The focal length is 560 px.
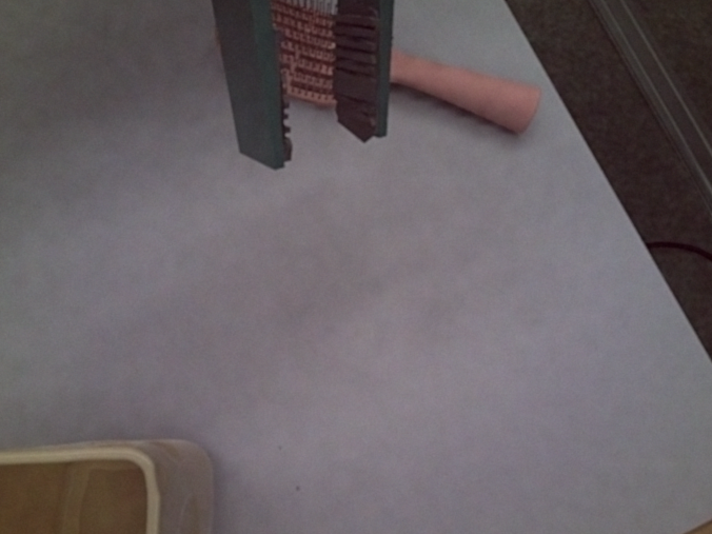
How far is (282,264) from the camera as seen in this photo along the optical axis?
35.8 centimetres

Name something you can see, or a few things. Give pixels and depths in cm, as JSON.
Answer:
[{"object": "pink hairbrush", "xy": [483, 92], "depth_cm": 36.7}]

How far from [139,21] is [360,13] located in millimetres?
269

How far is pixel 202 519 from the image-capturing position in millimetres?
282

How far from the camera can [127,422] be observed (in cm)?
32.8

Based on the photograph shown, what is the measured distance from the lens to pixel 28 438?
0.32 metres

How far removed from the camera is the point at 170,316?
34.6 centimetres

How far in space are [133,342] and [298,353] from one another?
0.10 meters

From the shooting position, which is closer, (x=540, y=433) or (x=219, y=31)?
(x=219, y=31)

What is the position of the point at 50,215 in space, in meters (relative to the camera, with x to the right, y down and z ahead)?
(-0.195, -0.033, 0.359)

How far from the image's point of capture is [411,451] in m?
0.33

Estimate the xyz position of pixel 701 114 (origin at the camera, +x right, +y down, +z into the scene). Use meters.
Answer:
(0.700, -0.309, 1.136)

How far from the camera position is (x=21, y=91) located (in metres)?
0.38

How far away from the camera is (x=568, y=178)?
1.263ft

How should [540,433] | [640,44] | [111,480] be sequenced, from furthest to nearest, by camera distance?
[640,44]
[540,433]
[111,480]

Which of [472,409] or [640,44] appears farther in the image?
[640,44]

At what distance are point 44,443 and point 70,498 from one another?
0.04 meters
